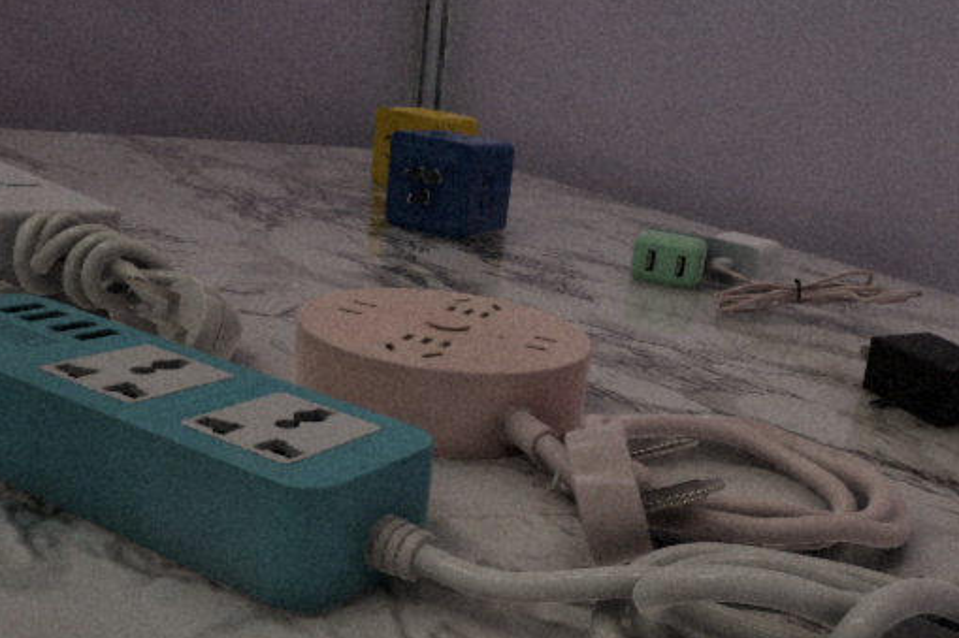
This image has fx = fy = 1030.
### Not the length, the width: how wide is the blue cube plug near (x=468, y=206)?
That'd be about 3.2 inches.

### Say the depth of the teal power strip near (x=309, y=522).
8.7 inches from the camera.

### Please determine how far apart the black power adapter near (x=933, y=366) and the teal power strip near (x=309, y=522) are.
Just about 11.4 inches.

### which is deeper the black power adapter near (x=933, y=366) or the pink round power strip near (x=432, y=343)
It's the black power adapter.

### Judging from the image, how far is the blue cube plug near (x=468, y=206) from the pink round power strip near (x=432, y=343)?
Somewhere around 13.1 inches.

